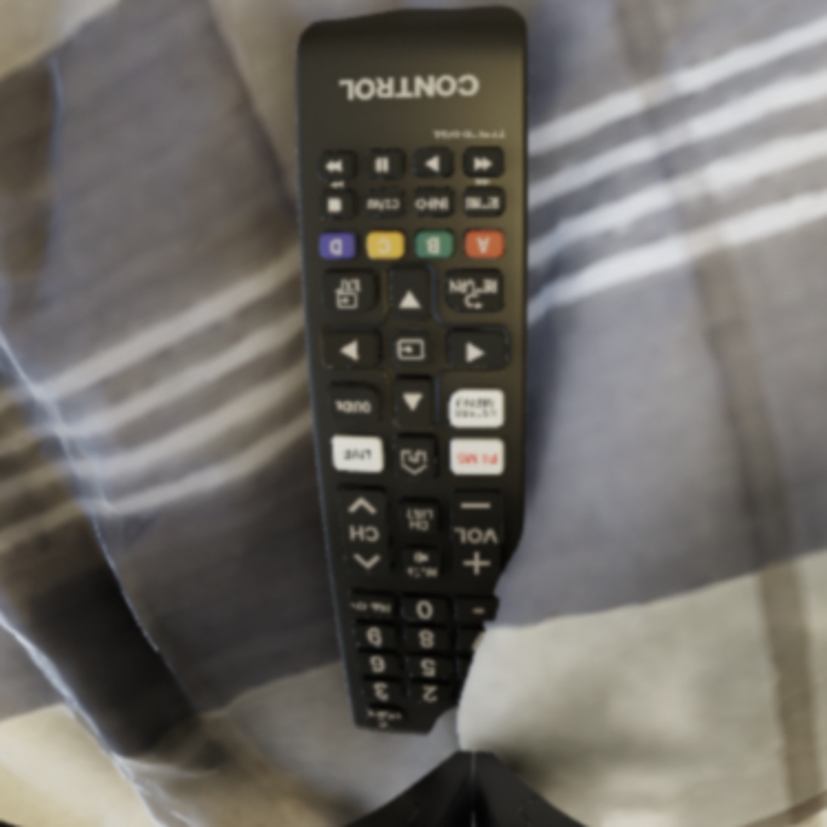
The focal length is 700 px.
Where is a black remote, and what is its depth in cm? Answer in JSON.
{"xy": [442, 462], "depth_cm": 13.6}
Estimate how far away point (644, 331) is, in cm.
12.6
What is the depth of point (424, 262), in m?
0.126
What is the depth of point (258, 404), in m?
0.139
